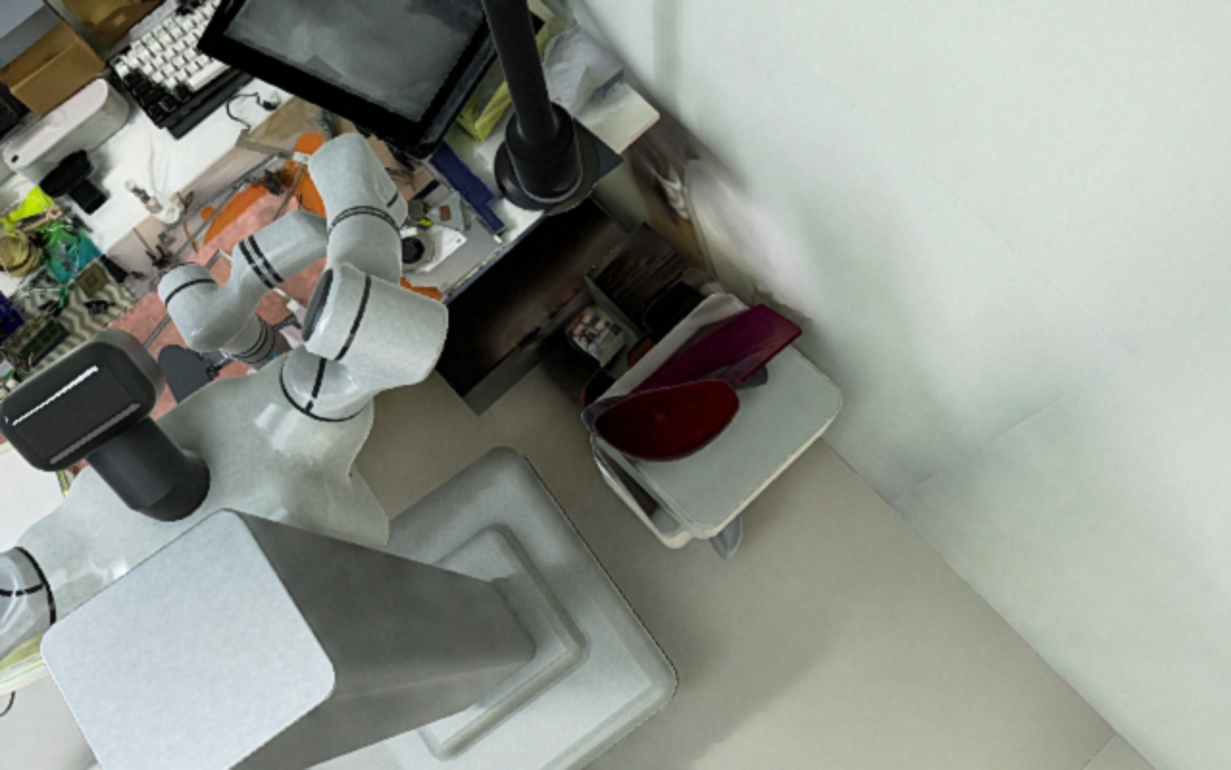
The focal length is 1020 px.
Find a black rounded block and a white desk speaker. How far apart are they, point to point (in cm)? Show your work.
Black rounded block: pixel (70, 168), depth ≈ 149.9 cm
White desk speaker: pixel (37, 145), depth ≈ 147.6 cm
Difference in the image plane ≈ 4.5 cm
Depth difference = 149.9 - 147.6 = 2.3 cm
Straight-line distance = √(difference in the image plane² + depth difference²) = √(4.5² + 2.3²) = 5.1 cm
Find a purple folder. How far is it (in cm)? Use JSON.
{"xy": [737, 345], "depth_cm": 160.3}
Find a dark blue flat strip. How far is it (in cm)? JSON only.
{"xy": [454, 166], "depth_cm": 148.4}
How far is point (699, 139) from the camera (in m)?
1.464
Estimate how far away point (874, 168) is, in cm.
111.6
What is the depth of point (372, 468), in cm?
216.9
